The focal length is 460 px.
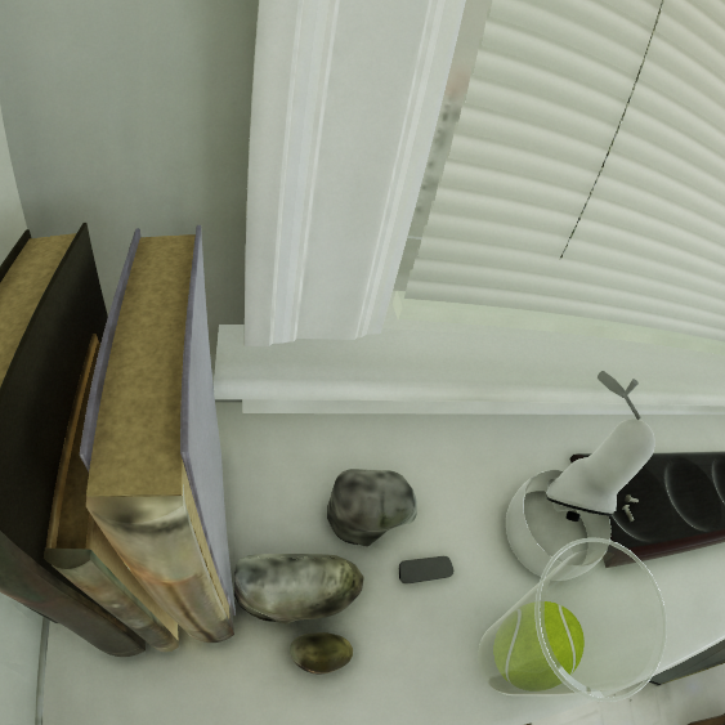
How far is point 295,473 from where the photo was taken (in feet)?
1.140

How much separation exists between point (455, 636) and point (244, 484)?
194 mm

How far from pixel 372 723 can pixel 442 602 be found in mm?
100

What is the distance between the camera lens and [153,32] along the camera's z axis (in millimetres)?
175

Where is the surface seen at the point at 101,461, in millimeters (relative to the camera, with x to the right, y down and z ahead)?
(-75, 28, 115)

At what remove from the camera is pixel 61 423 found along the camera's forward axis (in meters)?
0.149

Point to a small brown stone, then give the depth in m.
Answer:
(332, 657), 0.231 m

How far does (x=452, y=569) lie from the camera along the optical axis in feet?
1.013

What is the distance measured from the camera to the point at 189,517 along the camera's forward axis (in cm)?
12.4

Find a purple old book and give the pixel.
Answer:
(184, 545)

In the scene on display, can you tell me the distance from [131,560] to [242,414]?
253 millimetres

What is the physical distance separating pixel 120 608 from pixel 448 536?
0.247 metres

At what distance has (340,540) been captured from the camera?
314 mm

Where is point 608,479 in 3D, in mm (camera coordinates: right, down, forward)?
(181, 80, 295)

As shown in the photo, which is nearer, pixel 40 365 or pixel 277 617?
pixel 40 365

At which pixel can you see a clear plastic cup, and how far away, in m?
(623, 631), 0.216 m

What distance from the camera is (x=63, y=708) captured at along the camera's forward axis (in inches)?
7.24

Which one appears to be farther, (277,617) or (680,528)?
(680,528)

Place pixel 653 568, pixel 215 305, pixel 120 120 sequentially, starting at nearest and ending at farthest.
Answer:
pixel 120 120, pixel 215 305, pixel 653 568

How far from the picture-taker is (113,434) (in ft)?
0.401
